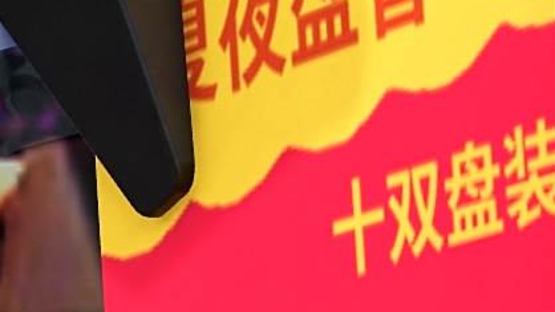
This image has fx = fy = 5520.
Pixel (254, 154) lies at roughly twenty-one inches from the camera.
The scene depth at pixel (173, 92) is twenty-two inches.
Pixel (525, 13) sits nineteen inches from the camera.
From the viewpoint of this photo, pixel (263, 190) is twenty-one inches away.
The range from the camera to pixel (404, 149) is twenty inches.
Pixel (179, 134) has a depth from the camera of twenty-two inches.
As the crow flies, pixel (404, 149) to pixel (525, 13) is one inch.
